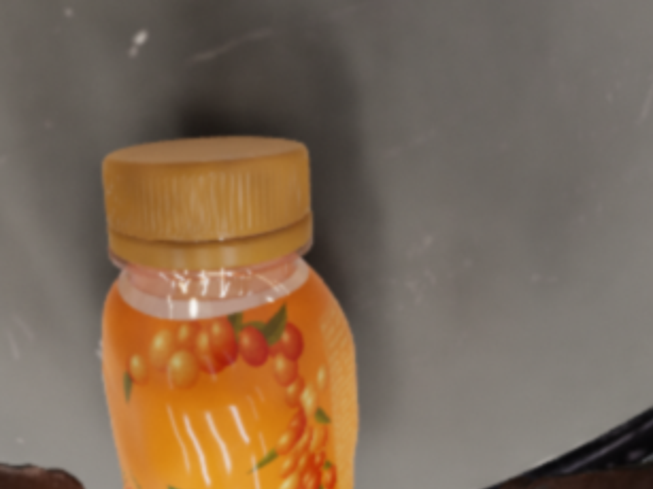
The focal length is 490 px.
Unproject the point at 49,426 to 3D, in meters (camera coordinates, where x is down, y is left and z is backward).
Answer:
(0.066, 0.097, -0.145)

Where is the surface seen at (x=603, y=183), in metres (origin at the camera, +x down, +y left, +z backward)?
(-0.017, -0.083, -0.130)

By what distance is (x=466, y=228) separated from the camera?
0.130m

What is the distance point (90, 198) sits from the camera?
0.117 m

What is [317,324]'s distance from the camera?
0.093 m

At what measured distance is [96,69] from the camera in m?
0.105

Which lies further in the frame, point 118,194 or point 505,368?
point 505,368

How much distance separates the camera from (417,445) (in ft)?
0.528

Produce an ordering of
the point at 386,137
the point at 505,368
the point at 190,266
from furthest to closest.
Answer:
1. the point at 505,368
2. the point at 386,137
3. the point at 190,266

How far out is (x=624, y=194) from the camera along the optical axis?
0.432 ft

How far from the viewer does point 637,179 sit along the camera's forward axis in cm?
13.0

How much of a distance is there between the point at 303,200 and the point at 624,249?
0.114 meters

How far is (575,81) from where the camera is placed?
4.61 inches

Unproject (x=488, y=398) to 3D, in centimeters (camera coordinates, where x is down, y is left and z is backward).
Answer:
(5.3, -5.6, -15.6)

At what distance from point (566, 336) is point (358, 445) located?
0.262ft

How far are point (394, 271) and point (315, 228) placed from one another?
25 millimetres

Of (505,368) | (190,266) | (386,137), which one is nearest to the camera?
(190,266)

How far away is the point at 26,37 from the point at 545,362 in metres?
0.185

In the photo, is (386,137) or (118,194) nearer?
(118,194)

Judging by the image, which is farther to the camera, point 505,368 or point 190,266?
point 505,368

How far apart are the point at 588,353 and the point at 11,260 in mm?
191

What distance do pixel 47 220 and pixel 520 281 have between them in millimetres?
137

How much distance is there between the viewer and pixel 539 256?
5.37 inches
